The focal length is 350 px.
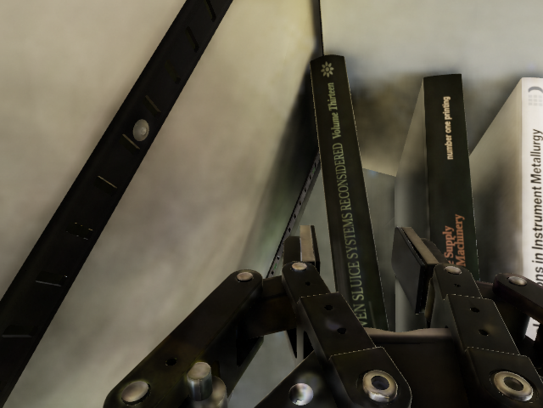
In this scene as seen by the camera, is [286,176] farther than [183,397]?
Yes

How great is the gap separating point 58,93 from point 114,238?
0.05 metres

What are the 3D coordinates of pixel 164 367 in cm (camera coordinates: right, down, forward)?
(-2.4, 3.7, 8.0)

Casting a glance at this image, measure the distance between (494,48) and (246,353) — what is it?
0.20m

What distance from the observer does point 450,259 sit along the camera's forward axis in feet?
0.56

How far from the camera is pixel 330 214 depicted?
0.20 m

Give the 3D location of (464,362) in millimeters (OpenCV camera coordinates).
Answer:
(42, 34, 74)

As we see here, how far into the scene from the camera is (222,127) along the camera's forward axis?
160mm

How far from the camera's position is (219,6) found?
5.03 inches

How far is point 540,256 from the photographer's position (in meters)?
0.16

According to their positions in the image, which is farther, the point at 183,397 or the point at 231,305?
the point at 231,305

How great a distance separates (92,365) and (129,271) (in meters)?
0.04

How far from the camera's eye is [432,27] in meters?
0.19

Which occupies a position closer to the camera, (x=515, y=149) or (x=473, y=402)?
(x=473, y=402)

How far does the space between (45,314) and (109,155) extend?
47 millimetres

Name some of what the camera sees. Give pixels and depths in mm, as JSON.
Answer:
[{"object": "black book", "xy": [336, 123], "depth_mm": 212}]

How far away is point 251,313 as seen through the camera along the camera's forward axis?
0.11m

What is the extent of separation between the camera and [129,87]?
0.341 feet
